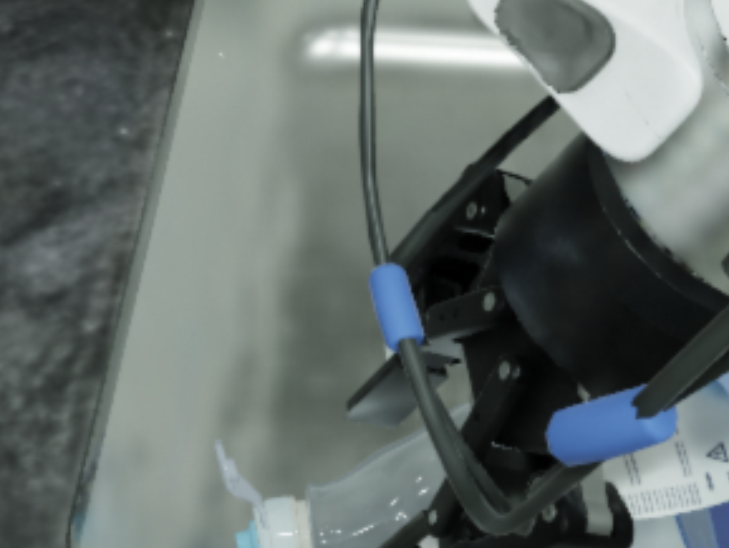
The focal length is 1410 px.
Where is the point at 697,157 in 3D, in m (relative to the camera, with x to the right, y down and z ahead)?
(0.080, -0.028, 0.338)

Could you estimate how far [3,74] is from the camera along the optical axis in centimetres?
51.3

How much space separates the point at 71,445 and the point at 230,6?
0.869ft

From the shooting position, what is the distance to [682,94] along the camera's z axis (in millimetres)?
336

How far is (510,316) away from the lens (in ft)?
1.434

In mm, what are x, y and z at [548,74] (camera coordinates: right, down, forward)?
(47, -50, 359)

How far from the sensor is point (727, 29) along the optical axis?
13.01 inches

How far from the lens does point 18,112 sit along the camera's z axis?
0.502 m

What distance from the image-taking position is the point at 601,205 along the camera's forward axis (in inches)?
14.54

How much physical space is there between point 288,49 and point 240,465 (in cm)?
23.0

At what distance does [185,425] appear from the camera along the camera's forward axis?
1.811ft

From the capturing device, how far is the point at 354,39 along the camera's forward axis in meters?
0.712

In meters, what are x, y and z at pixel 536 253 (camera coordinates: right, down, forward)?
(0.047, -0.006, 0.389)

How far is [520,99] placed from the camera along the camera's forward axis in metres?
0.697
